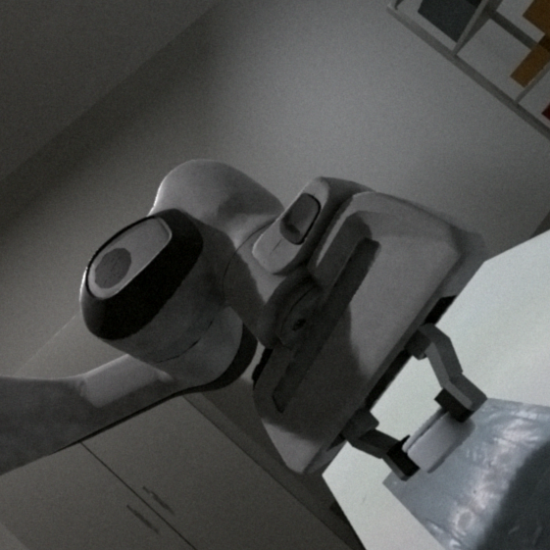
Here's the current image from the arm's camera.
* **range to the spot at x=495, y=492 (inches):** 14
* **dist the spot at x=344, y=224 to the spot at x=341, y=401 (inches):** 4
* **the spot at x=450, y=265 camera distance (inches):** 7
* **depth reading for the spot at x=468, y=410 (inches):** 7
